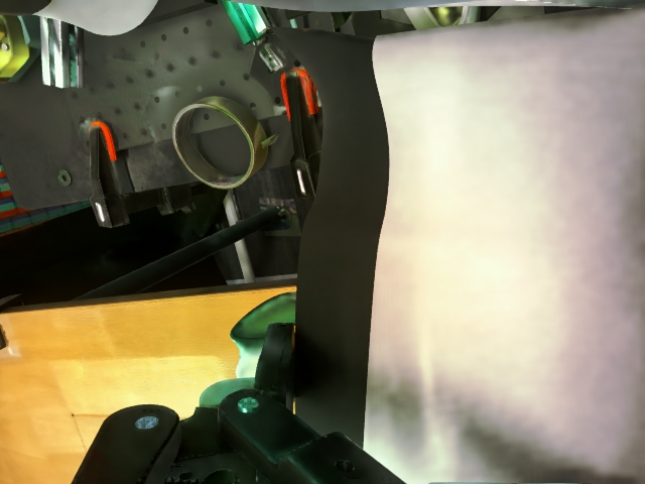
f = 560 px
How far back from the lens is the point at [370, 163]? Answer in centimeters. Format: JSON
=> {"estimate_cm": 13.4}
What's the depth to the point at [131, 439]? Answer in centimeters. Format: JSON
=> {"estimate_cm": 9.8}
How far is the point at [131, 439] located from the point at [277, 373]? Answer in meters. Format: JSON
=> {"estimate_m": 0.037}
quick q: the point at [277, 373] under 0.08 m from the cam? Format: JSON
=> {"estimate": false}
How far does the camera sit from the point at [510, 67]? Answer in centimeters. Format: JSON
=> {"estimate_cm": 11.4}
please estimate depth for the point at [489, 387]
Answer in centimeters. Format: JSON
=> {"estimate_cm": 10.9}
